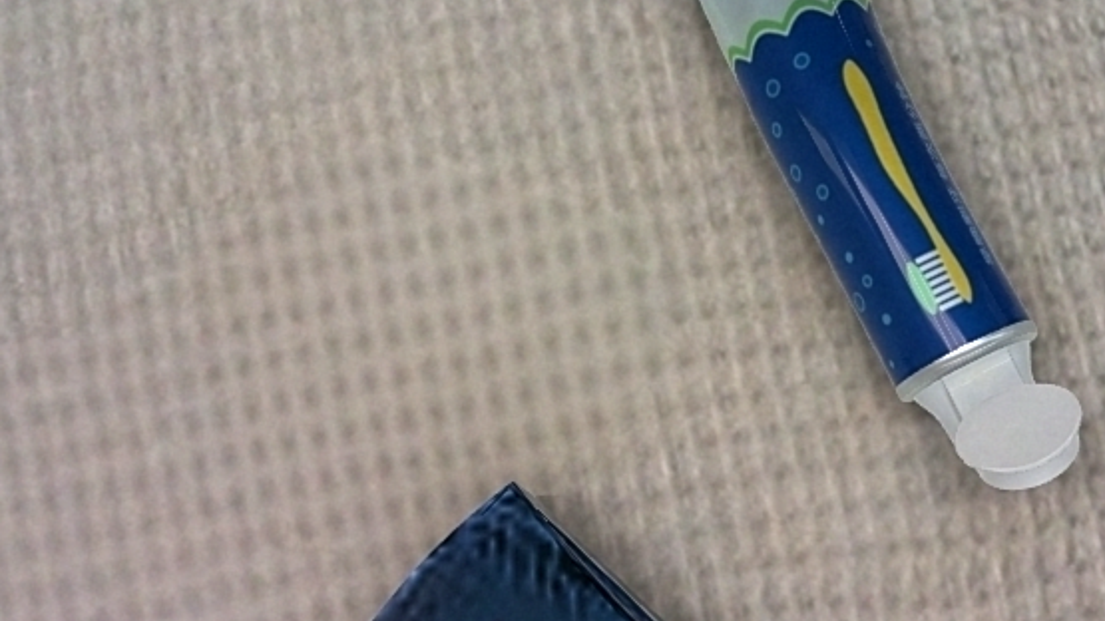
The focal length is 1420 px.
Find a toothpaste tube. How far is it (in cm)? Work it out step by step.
Pixel: (922, 305)
Opposite edges: (786, 181), (919, 112)
Span in pixels = sqrt((919 - 786)^2 + (181 - 112)^2) = 150 px
Physical span: about 3.8 cm
Distance from the camera = focal length * physical span / span in pixels = 1420 * 3.8 / 150 = 36.0 cm
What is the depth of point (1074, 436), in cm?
31.2
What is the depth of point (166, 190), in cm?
38.4
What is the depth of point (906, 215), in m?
0.345
